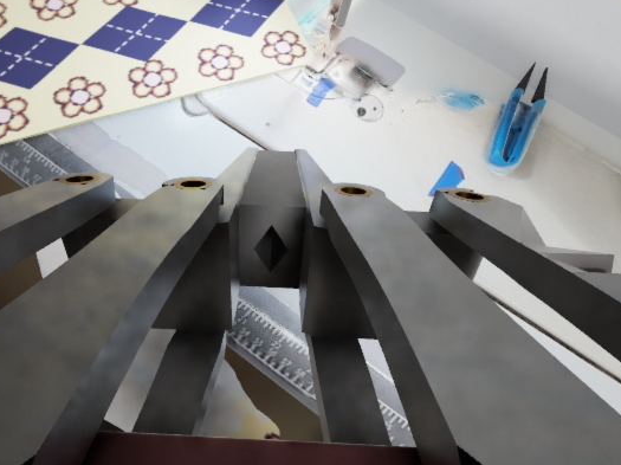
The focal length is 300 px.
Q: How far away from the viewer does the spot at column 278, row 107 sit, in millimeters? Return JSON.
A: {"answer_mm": 224}
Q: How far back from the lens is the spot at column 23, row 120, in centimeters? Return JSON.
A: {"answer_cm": 18.0}
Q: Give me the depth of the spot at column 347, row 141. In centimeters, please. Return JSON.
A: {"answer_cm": 22.5}
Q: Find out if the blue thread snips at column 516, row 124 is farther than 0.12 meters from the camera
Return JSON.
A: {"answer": true}
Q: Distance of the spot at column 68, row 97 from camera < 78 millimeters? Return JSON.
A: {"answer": false}
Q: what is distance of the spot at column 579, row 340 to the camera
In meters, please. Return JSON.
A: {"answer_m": 0.205}
